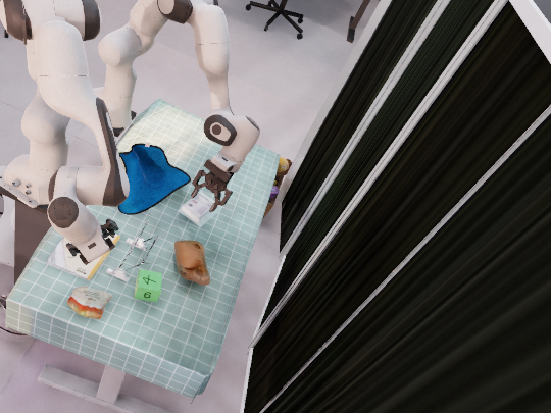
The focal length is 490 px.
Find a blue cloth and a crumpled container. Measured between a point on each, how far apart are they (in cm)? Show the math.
Blue cloth: at (149, 181), depth: about 183.3 cm
Crumpled container: at (91, 299), depth: about 142.4 cm
Offset in the image plane: about 39.9 cm
Depth offset = 183.3 - 142.4 = 40.9 cm
Straight-line distance = sqrt(offset in the image plane^2 + depth offset^2) = sqrt(39.9^2 + 40.9^2) = 57.1 cm
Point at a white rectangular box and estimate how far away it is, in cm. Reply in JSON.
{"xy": [201, 213], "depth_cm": 170.1}
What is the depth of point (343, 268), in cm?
156.8
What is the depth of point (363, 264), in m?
1.43
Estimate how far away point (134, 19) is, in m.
1.64
